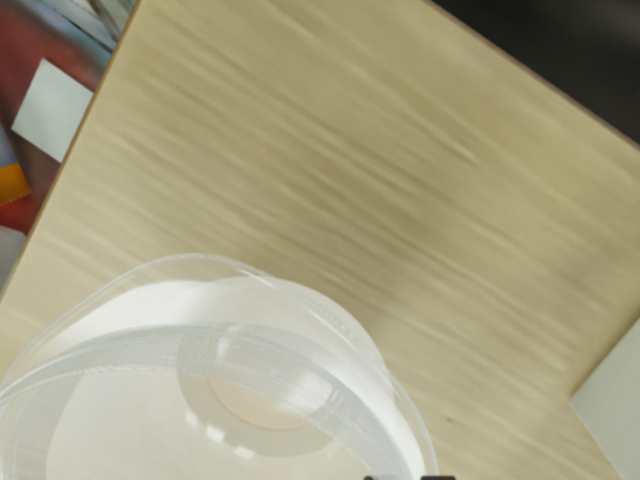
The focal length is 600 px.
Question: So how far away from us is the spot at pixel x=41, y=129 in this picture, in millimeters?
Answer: Approx. 366 mm.

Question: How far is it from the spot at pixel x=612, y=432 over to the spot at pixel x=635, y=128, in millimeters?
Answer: Approx. 826 mm.

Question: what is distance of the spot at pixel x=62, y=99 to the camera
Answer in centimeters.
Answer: Approx. 36 cm.

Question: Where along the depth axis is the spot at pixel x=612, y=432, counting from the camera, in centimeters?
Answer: Approx. 17 cm.

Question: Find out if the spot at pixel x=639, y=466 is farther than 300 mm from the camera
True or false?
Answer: False.

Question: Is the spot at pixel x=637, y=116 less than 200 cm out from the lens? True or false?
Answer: True.

